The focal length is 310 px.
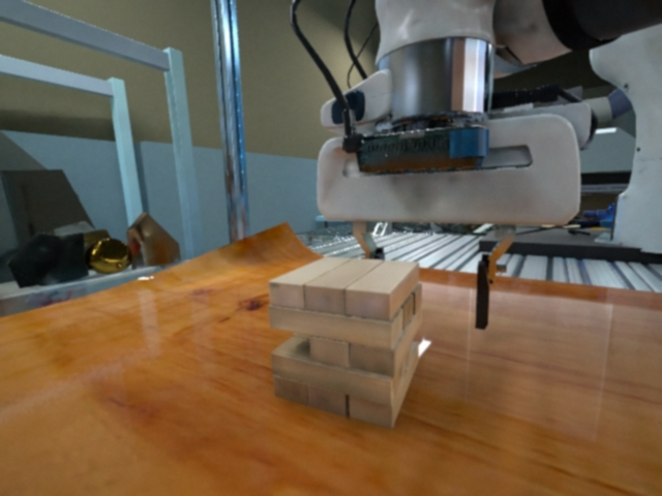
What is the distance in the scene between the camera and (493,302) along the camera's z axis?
1.126ft

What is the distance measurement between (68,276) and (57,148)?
62.8cm

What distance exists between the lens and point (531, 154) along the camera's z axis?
212 millimetres

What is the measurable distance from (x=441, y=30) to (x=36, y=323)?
45.8 cm

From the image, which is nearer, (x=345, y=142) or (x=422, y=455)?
(x=422, y=455)

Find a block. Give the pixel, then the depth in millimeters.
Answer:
(325, 290), 168 millimeters

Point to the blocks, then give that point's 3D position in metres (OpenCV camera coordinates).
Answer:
(290,388), at (-0.025, 0.084, 0.188)

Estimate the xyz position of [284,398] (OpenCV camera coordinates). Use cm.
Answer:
(-2.8, 9.2, 19.1)

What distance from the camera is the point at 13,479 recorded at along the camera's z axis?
0.467 ft

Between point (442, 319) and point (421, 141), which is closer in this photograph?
point (421, 141)

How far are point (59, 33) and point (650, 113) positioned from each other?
4.415 ft

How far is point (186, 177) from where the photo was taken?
3.884ft

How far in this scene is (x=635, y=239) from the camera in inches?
19.54

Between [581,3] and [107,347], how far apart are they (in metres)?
0.43

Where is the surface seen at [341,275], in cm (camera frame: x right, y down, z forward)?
(0.7, 1.7, 19.0)

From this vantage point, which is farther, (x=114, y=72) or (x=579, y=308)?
(x=114, y=72)

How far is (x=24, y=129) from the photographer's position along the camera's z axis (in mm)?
1211

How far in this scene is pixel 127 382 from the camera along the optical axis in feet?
0.71

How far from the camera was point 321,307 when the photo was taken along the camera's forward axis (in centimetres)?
17.1
